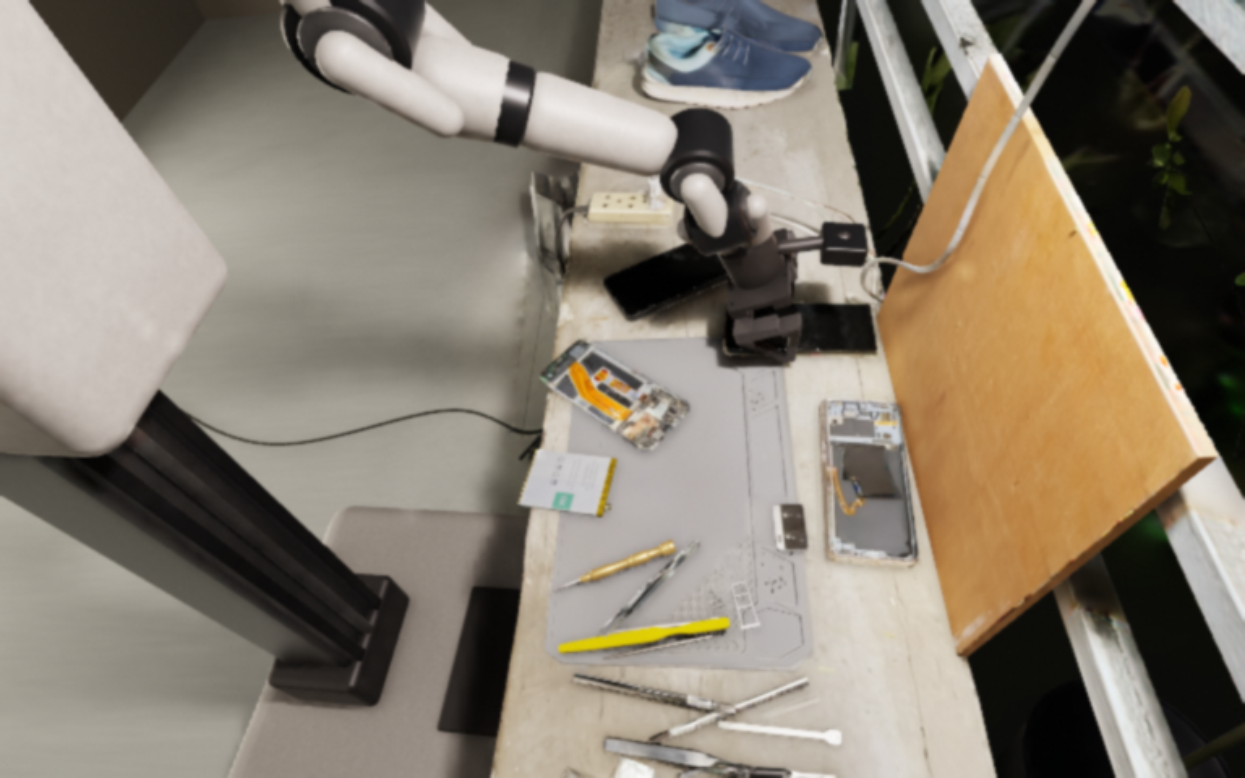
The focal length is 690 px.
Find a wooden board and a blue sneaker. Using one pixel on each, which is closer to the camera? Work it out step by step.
Wooden board: at (1033, 410), depth ≈ 46.7 cm
Blue sneaker: at (671, 64), depth ≈ 112.0 cm
Compare the depths: 46.7 < 112.0
Closer: wooden board
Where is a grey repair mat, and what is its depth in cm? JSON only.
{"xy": [736, 409], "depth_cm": 73.9}
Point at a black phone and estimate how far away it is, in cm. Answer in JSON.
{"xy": [681, 273], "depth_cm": 86.1}
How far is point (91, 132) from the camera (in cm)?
38.3
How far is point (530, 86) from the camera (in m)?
0.53
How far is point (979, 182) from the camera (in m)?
0.50
